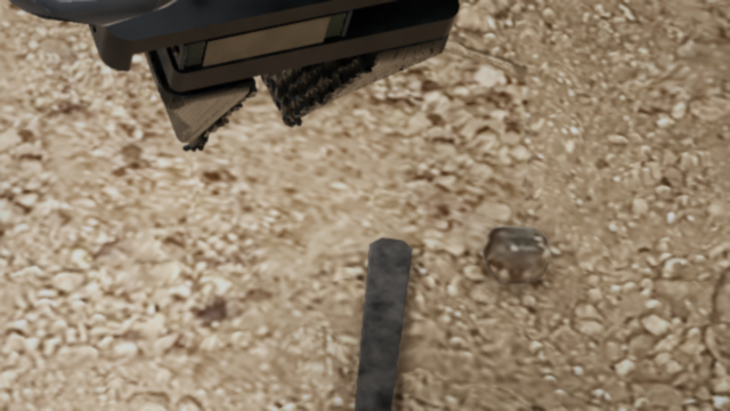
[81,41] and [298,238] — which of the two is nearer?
[298,238]

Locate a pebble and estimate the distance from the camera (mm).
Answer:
(510, 248), 728 mm

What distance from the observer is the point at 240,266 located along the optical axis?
0.728 meters

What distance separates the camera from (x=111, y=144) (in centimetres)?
76.1

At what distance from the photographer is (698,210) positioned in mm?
757

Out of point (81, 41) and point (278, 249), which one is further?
point (81, 41)

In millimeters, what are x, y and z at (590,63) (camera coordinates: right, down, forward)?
(68, -43, 805)

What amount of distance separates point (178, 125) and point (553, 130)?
0.148 m

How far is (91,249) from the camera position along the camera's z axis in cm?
73.0

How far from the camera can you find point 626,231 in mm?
753

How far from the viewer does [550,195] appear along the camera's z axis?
0.755 meters

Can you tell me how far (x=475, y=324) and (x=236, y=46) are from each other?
0.496ft

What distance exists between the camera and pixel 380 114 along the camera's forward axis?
2.547ft

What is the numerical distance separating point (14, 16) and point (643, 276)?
0.208 m

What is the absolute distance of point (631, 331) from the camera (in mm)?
720

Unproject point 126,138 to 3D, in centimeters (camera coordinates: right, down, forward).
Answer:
(-6.9, -1.9, 76.3)

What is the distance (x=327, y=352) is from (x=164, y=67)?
12.5 centimetres

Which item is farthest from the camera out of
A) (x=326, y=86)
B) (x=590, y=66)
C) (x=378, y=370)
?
(x=590, y=66)
